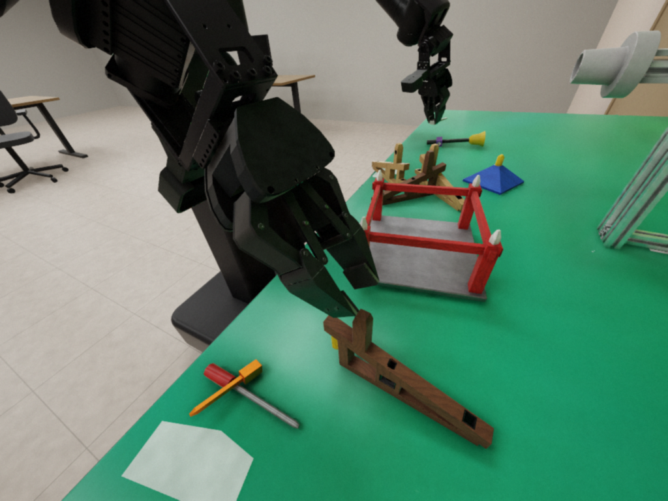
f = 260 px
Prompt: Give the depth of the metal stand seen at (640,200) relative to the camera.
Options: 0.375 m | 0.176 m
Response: 0.375 m

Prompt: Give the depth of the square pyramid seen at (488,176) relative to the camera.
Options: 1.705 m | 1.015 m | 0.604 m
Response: 0.604 m

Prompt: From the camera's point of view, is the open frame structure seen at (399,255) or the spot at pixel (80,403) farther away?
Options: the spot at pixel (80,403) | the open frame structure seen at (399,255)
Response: the spot at pixel (80,403)

